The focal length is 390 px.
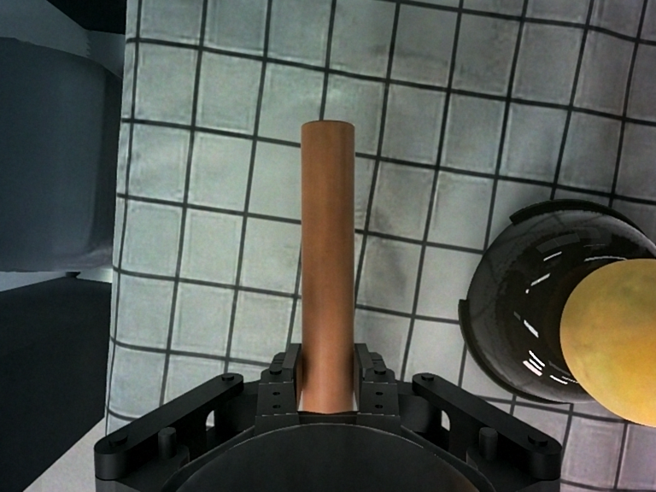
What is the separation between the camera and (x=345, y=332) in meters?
0.184

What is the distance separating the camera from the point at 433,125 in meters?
0.242

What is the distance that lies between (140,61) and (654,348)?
0.293 m

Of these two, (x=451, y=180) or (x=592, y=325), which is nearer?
(x=592, y=325)

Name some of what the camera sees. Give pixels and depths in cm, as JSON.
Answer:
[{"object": "brown wooden stick", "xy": [337, 285], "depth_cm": 18.1}]

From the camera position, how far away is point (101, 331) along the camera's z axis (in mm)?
450

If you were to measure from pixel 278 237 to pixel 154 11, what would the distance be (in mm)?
152

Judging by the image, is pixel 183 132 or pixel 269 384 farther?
pixel 183 132

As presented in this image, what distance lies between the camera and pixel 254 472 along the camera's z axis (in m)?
0.061

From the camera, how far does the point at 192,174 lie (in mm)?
243

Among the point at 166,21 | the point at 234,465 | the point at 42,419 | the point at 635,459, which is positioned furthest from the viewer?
the point at 42,419

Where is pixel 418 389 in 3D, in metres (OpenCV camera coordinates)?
(0.035, 0.055, 0.149)

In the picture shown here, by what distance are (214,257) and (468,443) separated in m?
0.179

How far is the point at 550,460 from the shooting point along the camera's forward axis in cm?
10.5

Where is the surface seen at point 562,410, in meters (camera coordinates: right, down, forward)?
(0.155, 0.109, 0.259)

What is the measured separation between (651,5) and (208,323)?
336 millimetres

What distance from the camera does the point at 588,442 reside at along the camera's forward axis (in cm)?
26.0

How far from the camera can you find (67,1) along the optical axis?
47.9 centimetres
